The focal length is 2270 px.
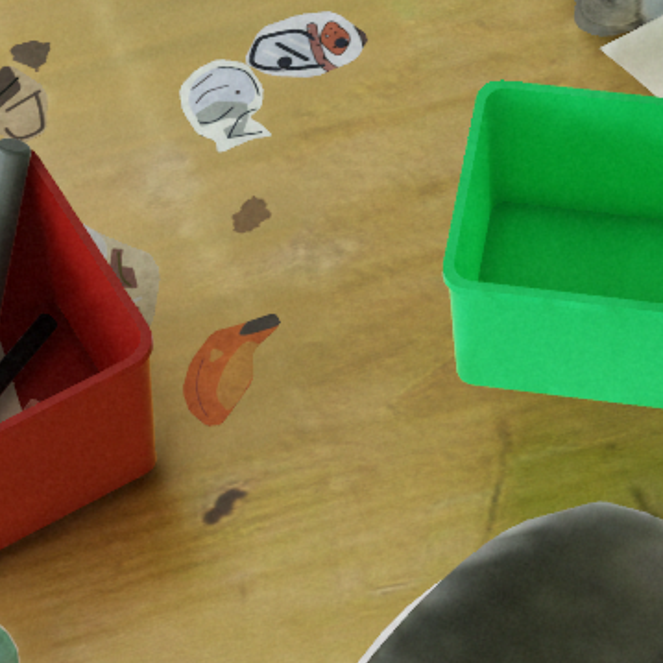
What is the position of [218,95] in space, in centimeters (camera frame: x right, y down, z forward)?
(-5.5, -11.6, 111.6)

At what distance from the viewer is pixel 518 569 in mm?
355

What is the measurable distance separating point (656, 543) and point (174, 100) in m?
0.778

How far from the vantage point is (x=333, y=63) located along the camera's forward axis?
1.120m

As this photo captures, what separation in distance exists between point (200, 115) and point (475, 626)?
2.560 feet

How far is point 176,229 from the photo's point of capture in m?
1.069

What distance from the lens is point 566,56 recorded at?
1107 millimetres

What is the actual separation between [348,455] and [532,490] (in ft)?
0.270

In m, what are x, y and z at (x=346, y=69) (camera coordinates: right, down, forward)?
(0.007, -0.129, 1.117)

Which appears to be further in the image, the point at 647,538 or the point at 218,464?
the point at 218,464

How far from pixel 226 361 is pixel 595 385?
0.200 meters

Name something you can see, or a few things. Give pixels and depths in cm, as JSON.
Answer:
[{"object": "thick cylindrical rod", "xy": [12, 183], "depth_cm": 97.2}]

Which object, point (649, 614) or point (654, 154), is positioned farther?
point (654, 154)

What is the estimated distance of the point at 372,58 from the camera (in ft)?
3.673

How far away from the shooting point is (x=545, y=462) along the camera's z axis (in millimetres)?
971

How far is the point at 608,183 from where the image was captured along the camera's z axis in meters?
0.937

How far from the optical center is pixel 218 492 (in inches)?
38.60

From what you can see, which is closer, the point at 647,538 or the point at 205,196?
the point at 647,538
